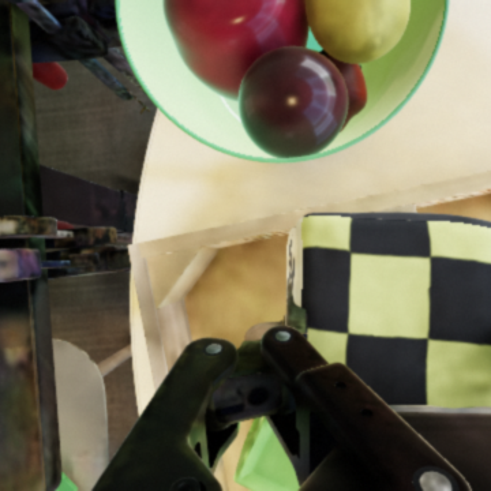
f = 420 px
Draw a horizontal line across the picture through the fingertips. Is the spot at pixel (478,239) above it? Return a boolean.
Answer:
true
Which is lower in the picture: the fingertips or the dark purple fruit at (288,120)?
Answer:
the fingertips
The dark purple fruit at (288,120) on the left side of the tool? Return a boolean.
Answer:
true
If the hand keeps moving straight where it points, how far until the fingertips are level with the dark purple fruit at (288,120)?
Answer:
1.9 in
